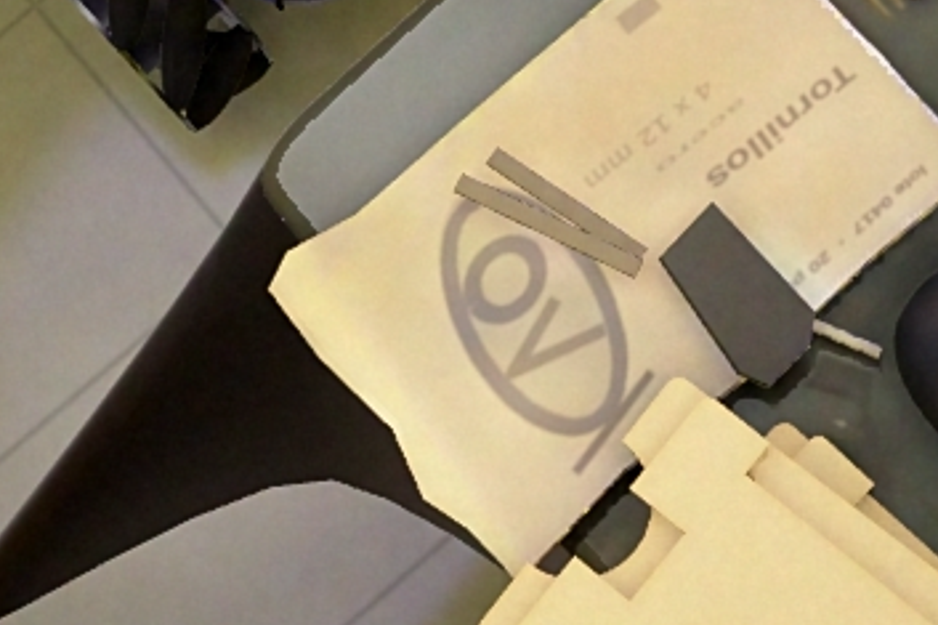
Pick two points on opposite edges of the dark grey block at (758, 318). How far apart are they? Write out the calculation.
Actual span ~ 2.8 cm
Endpoints: (725, 357), (788, 284)
Span in pixels = sqrt((788 - 725)**2 + (357 - 284)**2) = 96 px
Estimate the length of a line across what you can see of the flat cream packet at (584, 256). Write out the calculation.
Actual span ~ 17.8 cm
Endpoints: (390, 428), (848, 24)
Span in pixels = sqrt((848 - 390)**2 + (428 - 24)**2) = 611 px
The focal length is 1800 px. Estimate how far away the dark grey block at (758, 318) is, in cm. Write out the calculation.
Distance from the camera = focal length * actual span / span in pixels = 1800 * 2.8 / 96 = 52.5 cm
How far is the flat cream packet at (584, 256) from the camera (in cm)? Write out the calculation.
Distance from the camera = focal length * actual span / span in pixels = 1800 * 17.8 / 611 = 52.4 cm
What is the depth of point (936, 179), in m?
0.517
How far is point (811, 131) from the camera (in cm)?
52.2
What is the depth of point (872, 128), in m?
0.521
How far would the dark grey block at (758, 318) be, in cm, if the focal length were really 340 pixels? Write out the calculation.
Distance from the camera = focal length * actual span / span in pixels = 340 * 2.8 / 96 = 9.9 cm
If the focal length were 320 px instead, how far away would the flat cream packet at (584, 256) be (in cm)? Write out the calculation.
Distance from the camera = focal length * actual span / span in pixels = 320 * 17.8 / 611 = 9.3 cm
